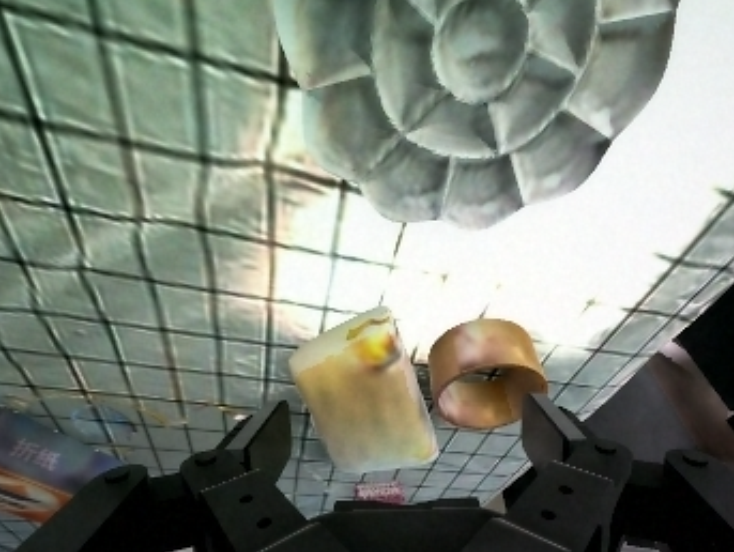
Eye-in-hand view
(1) What's the 3D distance the spot at pixel 309,202 to the spot at pixel 424,326, in mm? Reply in plain English.
Solution: Straight-line distance, the spot at pixel 309,202 to the spot at pixel 424,326: 128 millimetres.
(2) Can you tell how far the spot at pixel 570,304 is from the camera, in mm? Use a full sentence.
Solution: In this image, the depth of the spot at pixel 570,304 is roughly 284 millimetres.
(3) Tell me how far into the scene the spot at pixel 236,529 sits, measured from the camera. Measure in mm. Use a full sentence.
Solution: The estimated depth of the spot at pixel 236,529 from the camera is 66 millimetres.
(4) Need depth of the spot at pixel 396,60 from the camera. Measure in mm. Use a full sentence.
Solution: The camera sees the spot at pixel 396,60 at a depth of 197 millimetres.
